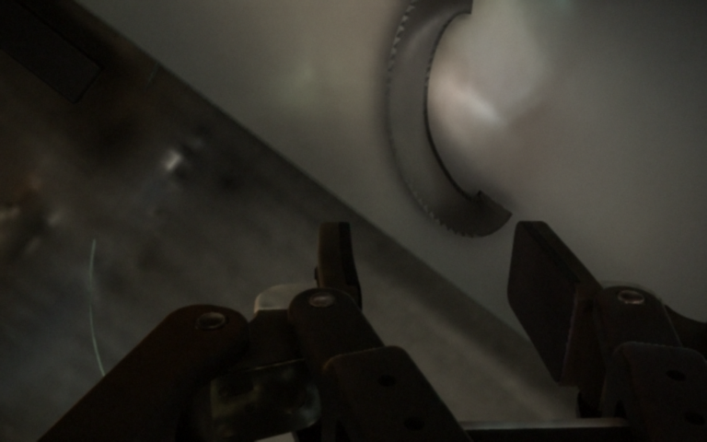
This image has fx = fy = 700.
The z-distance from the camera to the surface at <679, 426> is 8.5 cm.
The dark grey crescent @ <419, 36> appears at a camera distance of 24.6 cm.
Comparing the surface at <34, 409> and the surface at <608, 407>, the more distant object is the surface at <34, 409>.
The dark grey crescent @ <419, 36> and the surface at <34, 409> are 102.7 cm apart.
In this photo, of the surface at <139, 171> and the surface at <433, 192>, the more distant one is the surface at <139, 171>.
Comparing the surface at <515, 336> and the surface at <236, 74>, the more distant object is the surface at <515, 336>.
